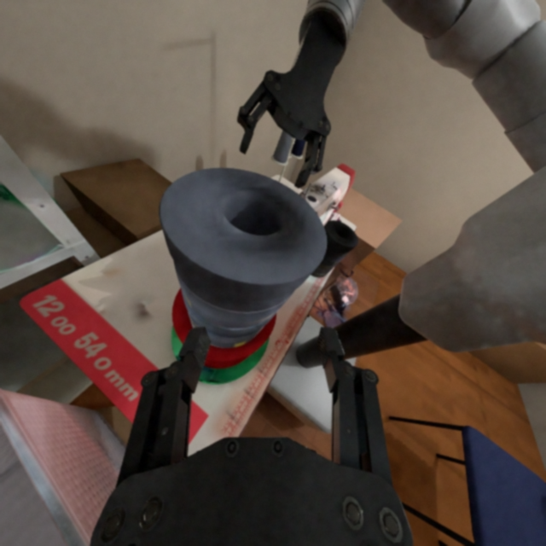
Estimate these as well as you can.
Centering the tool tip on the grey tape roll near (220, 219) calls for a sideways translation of 1.2 inches to the left.
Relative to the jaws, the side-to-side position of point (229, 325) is 1.5 inches to the left.
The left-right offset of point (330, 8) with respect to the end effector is 2.5 inches to the right.
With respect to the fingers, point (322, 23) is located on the right.
